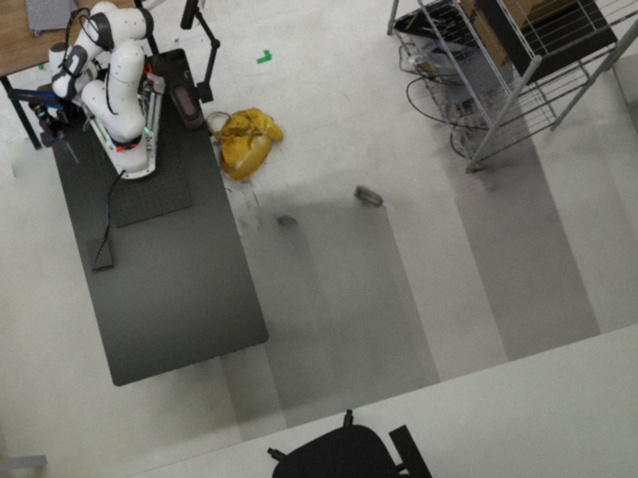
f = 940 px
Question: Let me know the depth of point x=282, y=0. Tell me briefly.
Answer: Relative to the camera, point x=282, y=0 sits at a depth of 456 centimetres.

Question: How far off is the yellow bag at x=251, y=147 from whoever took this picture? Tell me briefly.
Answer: The yellow bag at x=251, y=147 sits 430 centimetres from the camera.

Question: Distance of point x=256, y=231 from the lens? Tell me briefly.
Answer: From the viewpoint of this photo, point x=256, y=231 is 433 centimetres away.

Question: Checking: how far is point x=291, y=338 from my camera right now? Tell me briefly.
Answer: Measured from the camera, point x=291, y=338 is 423 centimetres away.

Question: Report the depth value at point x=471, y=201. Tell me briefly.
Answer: Seen from the camera, point x=471, y=201 lies at a depth of 437 centimetres.

